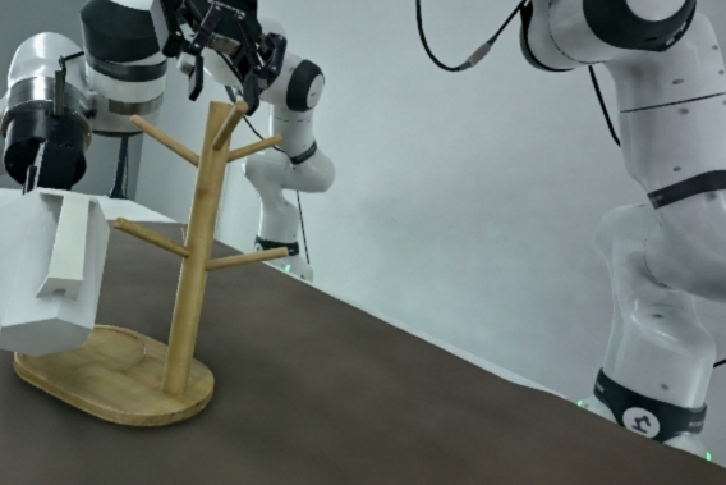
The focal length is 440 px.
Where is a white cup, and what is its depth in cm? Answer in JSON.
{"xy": [28, 312], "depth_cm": 29.5}
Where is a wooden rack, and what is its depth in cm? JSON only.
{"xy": [155, 378], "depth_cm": 44.8}
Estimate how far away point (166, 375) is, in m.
0.42
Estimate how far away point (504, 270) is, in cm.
122.9
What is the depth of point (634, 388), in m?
0.58
